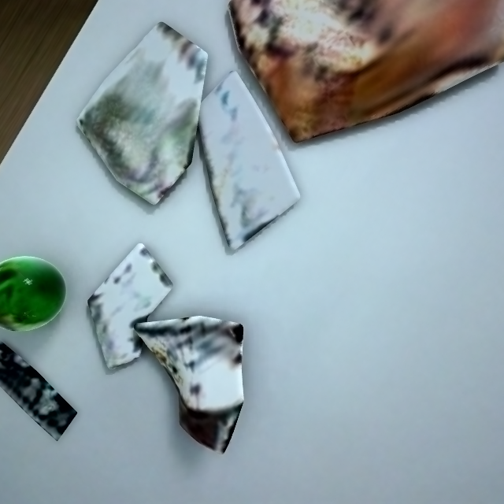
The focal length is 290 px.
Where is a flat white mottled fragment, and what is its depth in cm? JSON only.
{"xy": [126, 304], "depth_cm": 26.6}
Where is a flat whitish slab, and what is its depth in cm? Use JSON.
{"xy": [266, 189], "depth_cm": 24.8}
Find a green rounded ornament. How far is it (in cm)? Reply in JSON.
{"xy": [32, 300], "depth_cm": 23.3}
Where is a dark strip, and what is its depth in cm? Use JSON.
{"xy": [30, 392], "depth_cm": 28.8}
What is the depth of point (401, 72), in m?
0.220
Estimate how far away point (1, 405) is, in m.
0.296
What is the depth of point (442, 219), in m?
0.233
